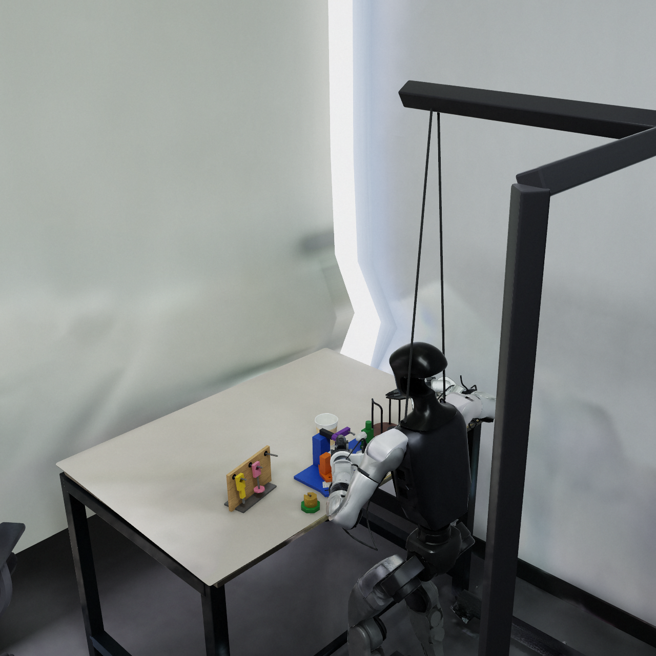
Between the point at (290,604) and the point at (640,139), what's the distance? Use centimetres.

The real-world distance between the point at (290,604) and the point at (640,139) is approximately 230 centimeters.

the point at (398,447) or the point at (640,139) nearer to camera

The point at (398,447) and the point at (640,139) differ in depth, and the closer of them is the point at (640,139).

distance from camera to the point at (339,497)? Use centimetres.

The camera sees the point at (339,497) at a depth of 218 centimeters.

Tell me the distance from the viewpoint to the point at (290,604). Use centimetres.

From where the picture was taken, the point at (290,604) is about 319 centimeters away.

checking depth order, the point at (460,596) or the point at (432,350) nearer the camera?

Between the point at (460,596) and the point at (432,350), the one more in the foreground is the point at (432,350).

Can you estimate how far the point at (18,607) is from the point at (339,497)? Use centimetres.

Straight-line distance, the point at (339,497) to the point at (18,607): 166 centimeters.

